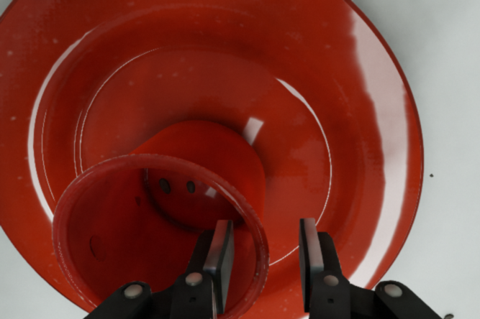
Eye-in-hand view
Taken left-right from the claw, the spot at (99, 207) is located 8.2 centimetres to the left.
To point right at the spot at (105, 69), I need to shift 9.3 centimetres to the left and 6.5 centimetres up.
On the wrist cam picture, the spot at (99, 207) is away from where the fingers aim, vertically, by 0.6 centimetres up.
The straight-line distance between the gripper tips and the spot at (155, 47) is 12.2 centimetres.
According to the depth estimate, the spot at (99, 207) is 16.9 centimetres from the camera.
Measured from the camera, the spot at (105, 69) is 19.7 centimetres away.
